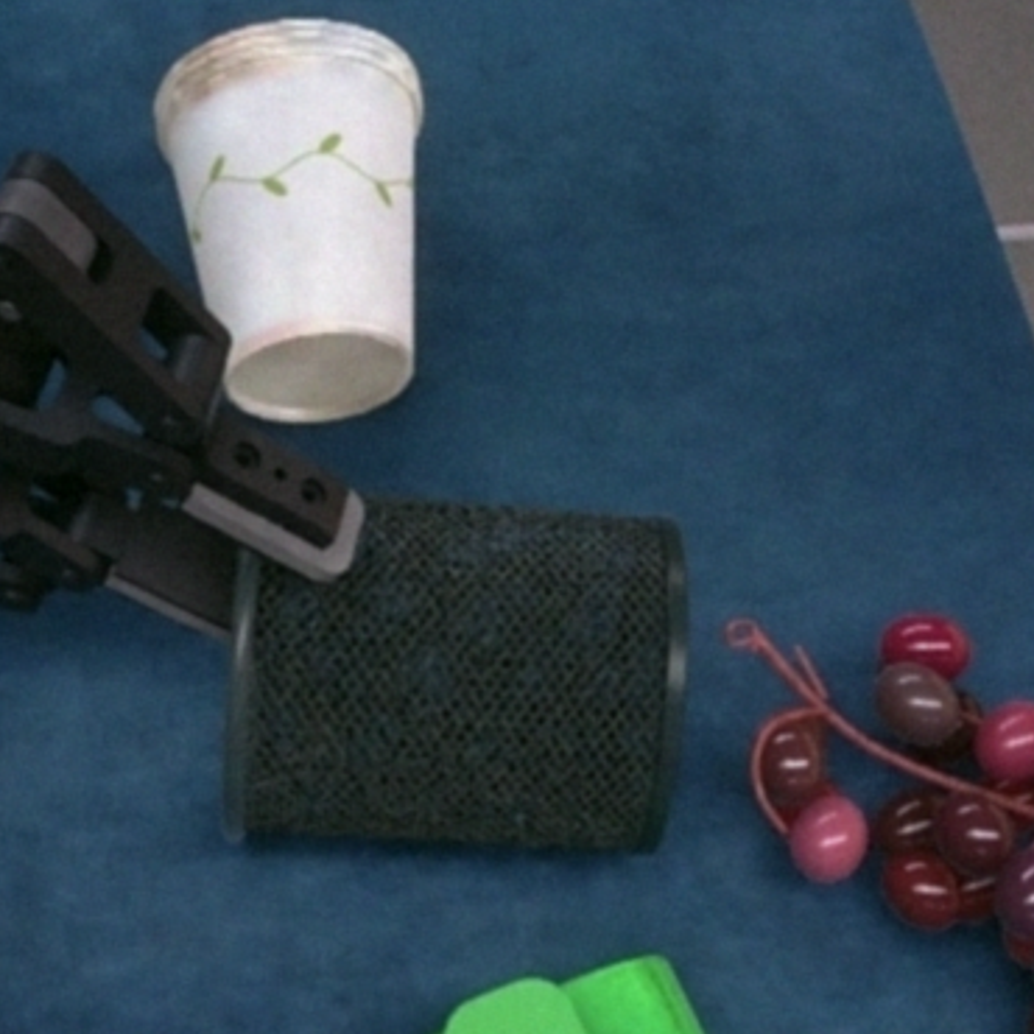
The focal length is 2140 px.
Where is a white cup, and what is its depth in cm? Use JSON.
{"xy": [266, 202], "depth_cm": 56.0}
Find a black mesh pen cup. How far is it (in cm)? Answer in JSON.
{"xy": [666, 632], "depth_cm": 47.4}
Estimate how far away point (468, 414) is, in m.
0.599
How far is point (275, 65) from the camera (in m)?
0.570
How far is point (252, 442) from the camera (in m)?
0.440
